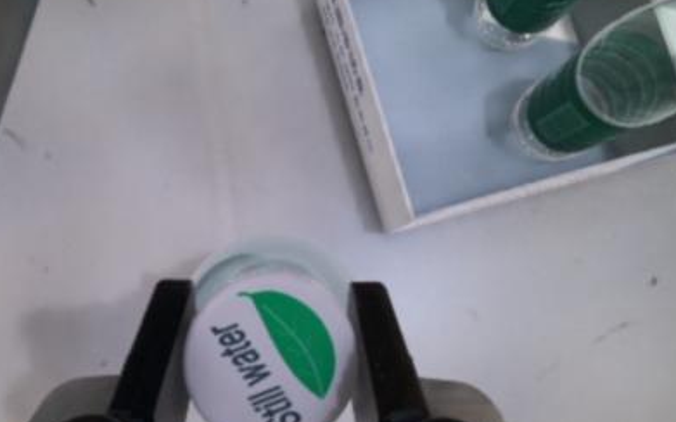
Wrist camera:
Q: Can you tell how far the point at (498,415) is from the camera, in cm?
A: 8 cm
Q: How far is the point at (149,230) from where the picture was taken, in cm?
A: 39 cm
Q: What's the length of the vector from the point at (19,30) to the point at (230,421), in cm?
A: 81 cm
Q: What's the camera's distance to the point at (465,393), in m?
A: 0.08 m
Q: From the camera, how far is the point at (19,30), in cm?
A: 70 cm
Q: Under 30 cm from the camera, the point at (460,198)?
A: nope
